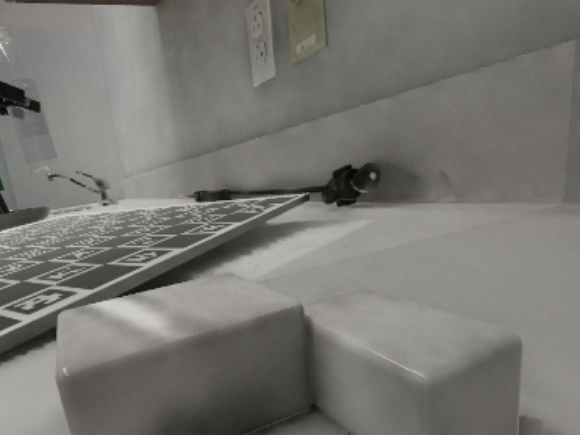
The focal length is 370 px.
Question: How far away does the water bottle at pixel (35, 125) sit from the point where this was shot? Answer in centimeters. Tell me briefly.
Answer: Roughly 73 cm from the viewpoint.

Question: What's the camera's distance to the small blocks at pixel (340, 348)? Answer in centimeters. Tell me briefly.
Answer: 7 cm or so.

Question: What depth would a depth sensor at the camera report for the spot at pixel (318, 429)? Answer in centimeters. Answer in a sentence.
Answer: It's roughly 7 cm from the lens.

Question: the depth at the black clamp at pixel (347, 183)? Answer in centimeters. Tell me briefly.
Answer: 40 cm from the camera.

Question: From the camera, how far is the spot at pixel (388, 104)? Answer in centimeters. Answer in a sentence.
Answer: Its depth is about 41 cm.

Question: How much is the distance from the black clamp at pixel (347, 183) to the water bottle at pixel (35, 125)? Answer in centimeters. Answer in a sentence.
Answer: I'd say 71 cm.

